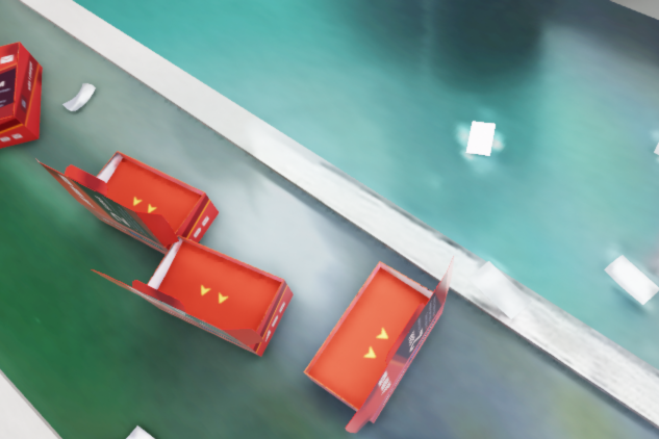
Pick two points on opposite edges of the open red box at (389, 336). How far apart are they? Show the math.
Physical span ≈ 8.5 cm
Endpoints: (347, 308), (416, 354)
Span in pixels = √((416 - 347)² + (354 - 308)²) = 83 px
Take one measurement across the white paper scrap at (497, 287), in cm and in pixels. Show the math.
Physical span ≈ 6.3 cm
Endpoints: (477, 269), (521, 310)
Span in pixels = √((521 - 477)² + (310 - 269)²) = 60 px
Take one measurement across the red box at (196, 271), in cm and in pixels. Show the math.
Physical span ≈ 8.5 cm
Endpoints: (176, 316), (208, 247)
Span in pixels = √((208 - 176)² + (316 - 247)²) = 76 px
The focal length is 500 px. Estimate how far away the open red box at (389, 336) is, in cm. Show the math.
Depth = focal length × physical span / span in pixels = 500 × 8.5 / 83 = 51.2 cm
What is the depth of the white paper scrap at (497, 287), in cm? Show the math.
Depth = focal length × physical span / span in pixels = 500 × 6.3 / 60 = 52.5 cm
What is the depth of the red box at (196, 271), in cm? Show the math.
Depth = focal length × physical span / span in pixels = 500 × 8.5 / 76 = 55.9 cm
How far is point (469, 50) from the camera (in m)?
0.699
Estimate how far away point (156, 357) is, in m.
0.581
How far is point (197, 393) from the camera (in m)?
0.559
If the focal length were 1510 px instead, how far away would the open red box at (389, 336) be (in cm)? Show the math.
Depth = focal length × physical span / span in pixels = 1510 × 8.5 / 83 = 154.6 cm
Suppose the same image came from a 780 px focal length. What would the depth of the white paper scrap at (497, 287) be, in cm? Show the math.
Depth = focal length × physical span / span in pixels = 780 × 6.3 / 60 = 81.9 cm
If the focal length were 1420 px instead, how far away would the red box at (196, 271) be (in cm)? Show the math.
Depth = focal length × physical span / span in pixels = 1420 × 8.5 / 76 = 158.8 cm
